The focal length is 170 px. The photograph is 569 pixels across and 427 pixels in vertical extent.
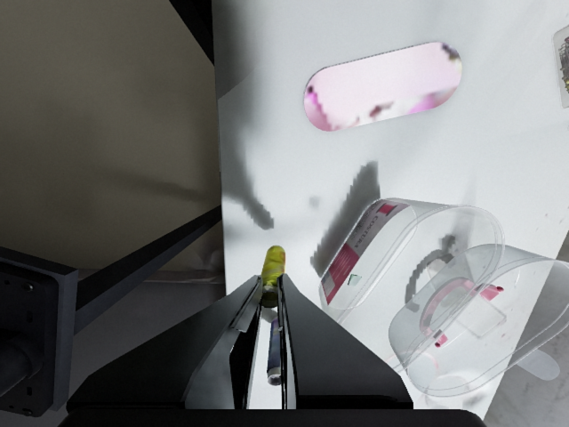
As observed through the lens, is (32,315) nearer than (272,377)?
No

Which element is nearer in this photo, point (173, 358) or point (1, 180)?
point (173, 358)

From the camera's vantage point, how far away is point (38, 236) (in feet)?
3.339

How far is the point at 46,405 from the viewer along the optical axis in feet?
0.689

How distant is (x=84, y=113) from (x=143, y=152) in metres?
0.319

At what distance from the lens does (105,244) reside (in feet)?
3.379

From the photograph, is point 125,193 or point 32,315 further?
point 125,193

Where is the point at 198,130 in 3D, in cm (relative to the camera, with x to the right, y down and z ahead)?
(-43.7, -42.3, 88.0)

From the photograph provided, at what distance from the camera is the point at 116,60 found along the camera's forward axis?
0.808m

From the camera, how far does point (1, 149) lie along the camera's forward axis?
2.957 ft

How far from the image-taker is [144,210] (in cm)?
98.0

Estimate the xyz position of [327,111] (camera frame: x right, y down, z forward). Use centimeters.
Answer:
(3.7, -8.7, 14.8)

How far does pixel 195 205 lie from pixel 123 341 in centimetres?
62.3

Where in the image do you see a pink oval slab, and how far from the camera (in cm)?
[392,75], 14.2 cm

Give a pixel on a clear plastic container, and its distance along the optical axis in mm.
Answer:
(420, 263), 158 mm

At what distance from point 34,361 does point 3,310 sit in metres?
0.061

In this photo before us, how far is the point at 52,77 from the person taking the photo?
824 mm

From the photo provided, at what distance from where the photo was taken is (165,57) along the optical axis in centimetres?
80.5

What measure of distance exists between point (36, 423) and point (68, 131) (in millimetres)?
1150
